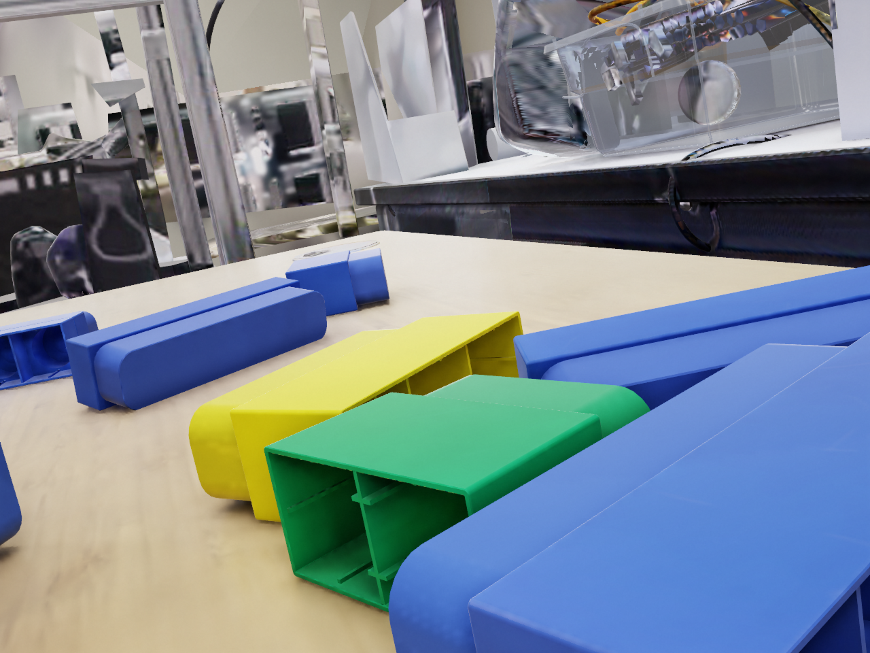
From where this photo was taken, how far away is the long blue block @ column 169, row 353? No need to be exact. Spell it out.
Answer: Forty centimetres.
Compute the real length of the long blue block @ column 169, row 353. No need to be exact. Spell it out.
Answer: Thirteen centimetres.
